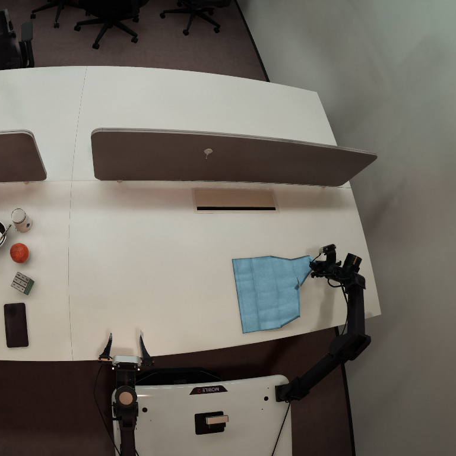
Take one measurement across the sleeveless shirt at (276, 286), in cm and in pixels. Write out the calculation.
Actual size ~ 29.5 cm
Edges: (272, 255), (282, 326)
Size in pixels = sqrt((282 - 272)**2 + (326 - 255)**2) = 72 px
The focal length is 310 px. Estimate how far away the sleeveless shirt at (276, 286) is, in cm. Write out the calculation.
Depth = focal length * actual size / size in pixels = 310 * 29.5 / 72 = 127.0 cm
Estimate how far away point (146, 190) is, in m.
1.264
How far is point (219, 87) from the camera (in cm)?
159.2
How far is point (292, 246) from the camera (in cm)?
136.6
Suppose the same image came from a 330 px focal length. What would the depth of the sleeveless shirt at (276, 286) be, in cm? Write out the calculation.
Depth = focal length * actual size / size in pixels = 330 * 29.5 / 72 = 135.2 cm
